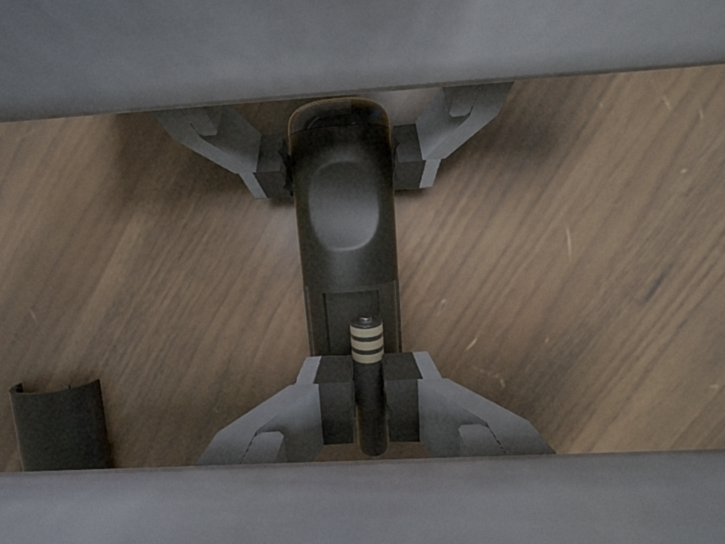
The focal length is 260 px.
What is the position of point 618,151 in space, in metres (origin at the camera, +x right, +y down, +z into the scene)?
(0.111, -0.054, 0.115)

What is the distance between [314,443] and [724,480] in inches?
2.64

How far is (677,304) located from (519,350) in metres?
0.075

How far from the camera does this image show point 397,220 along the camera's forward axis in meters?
0.118

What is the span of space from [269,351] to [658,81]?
0.210 metres

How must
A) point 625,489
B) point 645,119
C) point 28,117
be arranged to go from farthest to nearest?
point 645,119
point 28,117
point 625,489

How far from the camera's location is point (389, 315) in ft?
0.362

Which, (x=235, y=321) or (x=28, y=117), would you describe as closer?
(x=28, y=117)

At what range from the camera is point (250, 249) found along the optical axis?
0.390ft

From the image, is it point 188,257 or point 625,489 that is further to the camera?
point 188,257

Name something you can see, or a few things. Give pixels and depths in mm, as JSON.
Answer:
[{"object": "battery", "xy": [363, 372], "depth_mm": 81}]

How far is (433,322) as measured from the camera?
0.128m

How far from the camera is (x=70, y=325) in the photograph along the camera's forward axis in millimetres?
124

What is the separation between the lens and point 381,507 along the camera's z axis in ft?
0.098

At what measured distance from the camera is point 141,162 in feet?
0.361

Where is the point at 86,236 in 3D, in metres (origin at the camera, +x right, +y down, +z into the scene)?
(-0.130, -0.017, 0.116)

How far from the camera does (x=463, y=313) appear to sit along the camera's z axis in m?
0.128

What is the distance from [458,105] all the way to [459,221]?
0.059 m
